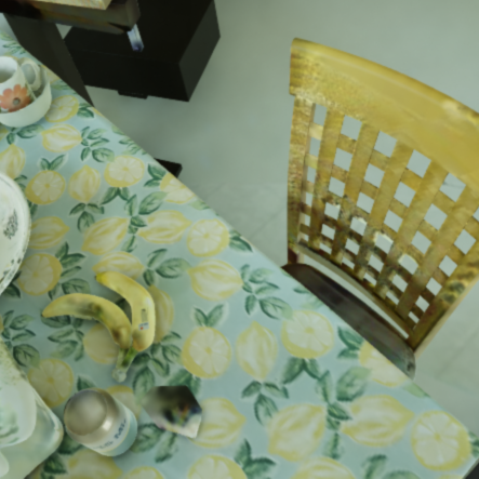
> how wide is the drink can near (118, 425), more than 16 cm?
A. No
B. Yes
A.
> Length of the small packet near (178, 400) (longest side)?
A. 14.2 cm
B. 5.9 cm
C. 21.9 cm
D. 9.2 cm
D.
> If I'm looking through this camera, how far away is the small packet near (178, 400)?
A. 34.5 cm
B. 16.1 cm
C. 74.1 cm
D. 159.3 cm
C.
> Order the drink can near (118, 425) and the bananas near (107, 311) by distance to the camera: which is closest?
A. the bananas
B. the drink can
B.
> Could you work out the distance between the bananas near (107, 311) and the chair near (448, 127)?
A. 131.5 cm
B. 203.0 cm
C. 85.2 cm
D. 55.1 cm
D.
